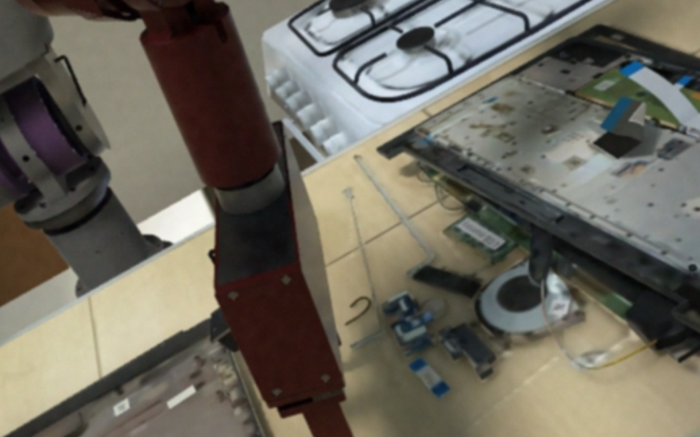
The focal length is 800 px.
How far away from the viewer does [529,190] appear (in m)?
0.637

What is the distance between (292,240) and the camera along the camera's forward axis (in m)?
0.400

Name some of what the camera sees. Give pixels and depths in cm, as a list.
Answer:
- blue circuit board (416,323): 60.7 cm
- green ram stick (497,250): 63.7 cm

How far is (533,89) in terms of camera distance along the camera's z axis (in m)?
0.762

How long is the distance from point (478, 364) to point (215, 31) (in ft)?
0.972

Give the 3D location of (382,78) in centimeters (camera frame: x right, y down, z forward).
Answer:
(4.6, -19.9, 114.5)

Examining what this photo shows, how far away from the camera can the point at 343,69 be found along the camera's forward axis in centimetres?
122.1

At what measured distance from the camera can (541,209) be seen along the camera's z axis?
61.6 centimetres

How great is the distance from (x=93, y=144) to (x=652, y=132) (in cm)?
62.5

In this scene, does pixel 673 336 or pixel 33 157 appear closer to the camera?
pixel 673 336

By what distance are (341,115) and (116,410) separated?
0.627 m

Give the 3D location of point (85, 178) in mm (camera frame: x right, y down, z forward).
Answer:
(-327, -49, 984)

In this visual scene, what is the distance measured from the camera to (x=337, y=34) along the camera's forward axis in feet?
4.388

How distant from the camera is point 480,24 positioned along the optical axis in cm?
115.8

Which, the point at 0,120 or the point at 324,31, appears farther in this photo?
the point at 324,31

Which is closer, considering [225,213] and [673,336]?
[225,213]

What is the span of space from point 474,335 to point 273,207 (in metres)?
0.211

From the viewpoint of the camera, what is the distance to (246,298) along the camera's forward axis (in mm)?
385
